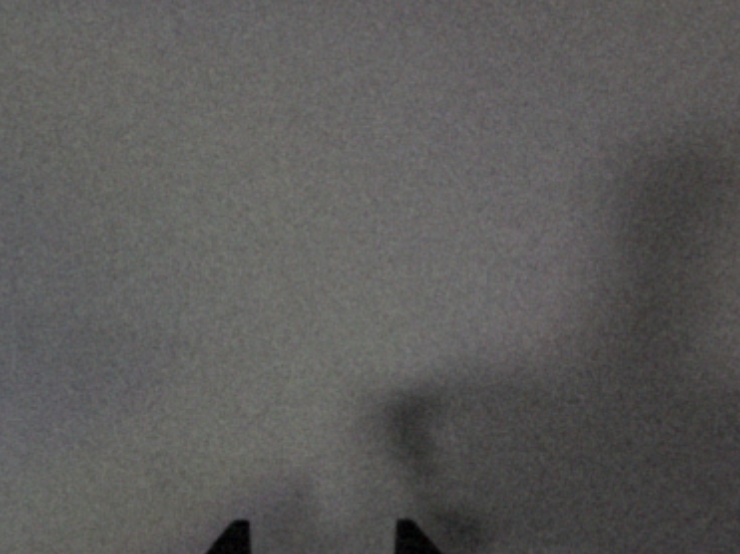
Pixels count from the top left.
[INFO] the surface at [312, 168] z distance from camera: 15 cm
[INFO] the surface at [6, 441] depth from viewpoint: 16 cm
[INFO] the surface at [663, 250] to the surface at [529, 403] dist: 6 cm
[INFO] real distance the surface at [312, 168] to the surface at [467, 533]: 14 cm
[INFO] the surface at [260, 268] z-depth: 16 cm
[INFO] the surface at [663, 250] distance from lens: 17 cm
